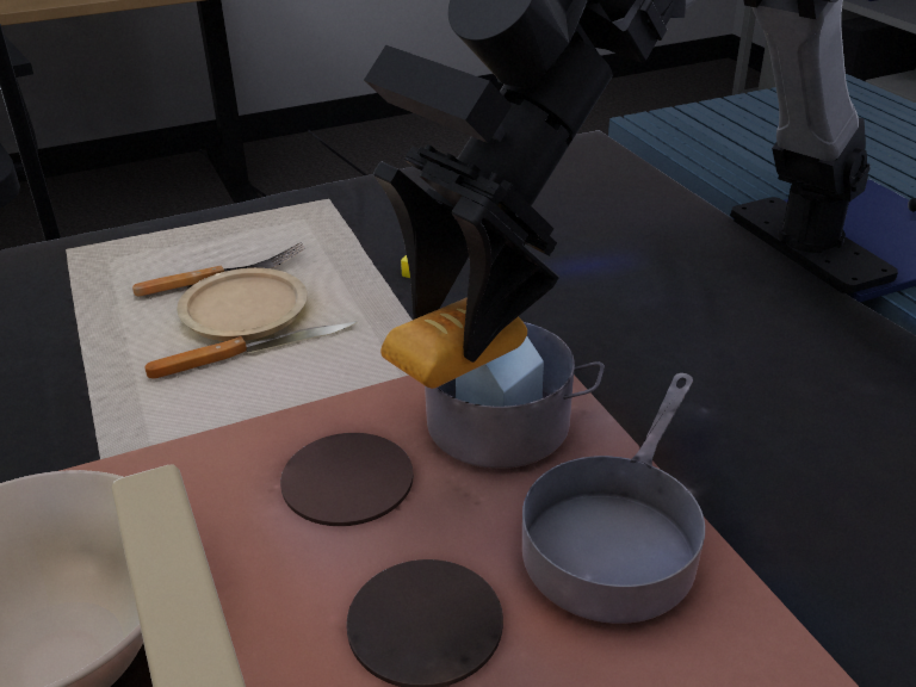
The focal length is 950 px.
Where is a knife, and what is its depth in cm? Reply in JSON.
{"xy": [202, 352], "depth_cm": 89.6}
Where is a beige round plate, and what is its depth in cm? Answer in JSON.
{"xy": [251, 302], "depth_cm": 97.9}
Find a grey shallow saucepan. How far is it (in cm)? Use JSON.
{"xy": [585, 563], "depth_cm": 63.0}
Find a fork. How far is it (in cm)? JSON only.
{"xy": [165, 283], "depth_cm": 100.4}
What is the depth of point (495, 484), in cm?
70.2
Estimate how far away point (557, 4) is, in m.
0.559
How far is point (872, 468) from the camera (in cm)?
77.2
